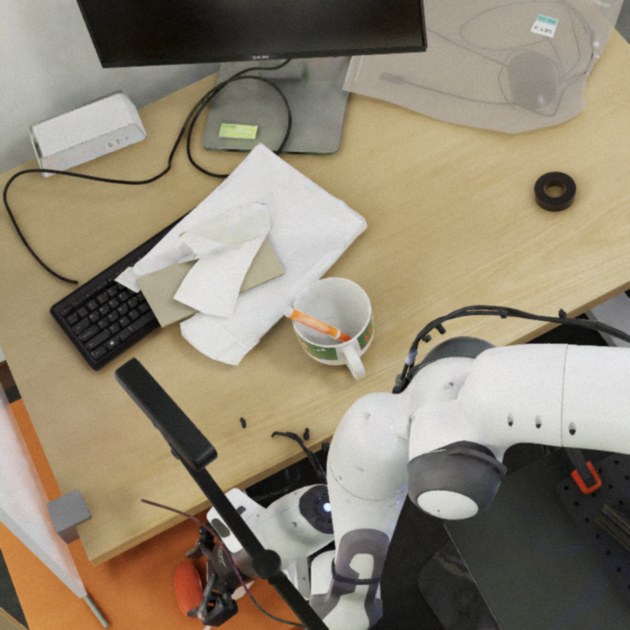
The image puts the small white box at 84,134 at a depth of 2.1 m.
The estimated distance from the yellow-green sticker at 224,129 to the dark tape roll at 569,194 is 0.6 m.
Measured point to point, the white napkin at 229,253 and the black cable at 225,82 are 0.4 m apart.
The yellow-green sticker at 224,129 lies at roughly 2.2 m from the camera.
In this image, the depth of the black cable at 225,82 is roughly 2.2 m.
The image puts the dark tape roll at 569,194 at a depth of 2.0 m.
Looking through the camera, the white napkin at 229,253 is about 2.0 m away.
